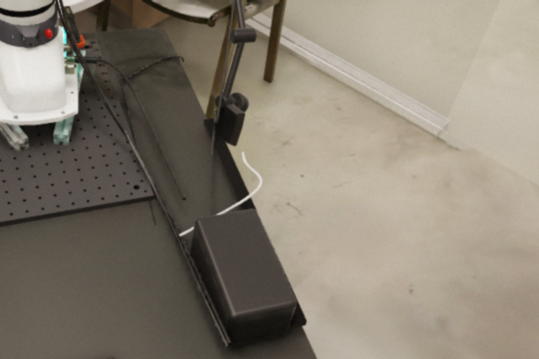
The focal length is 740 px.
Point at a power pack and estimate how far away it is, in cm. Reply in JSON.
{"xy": [257, 275], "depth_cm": 115.3}
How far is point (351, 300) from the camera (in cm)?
218.9
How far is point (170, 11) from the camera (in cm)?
232.0
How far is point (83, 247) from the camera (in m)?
1.24
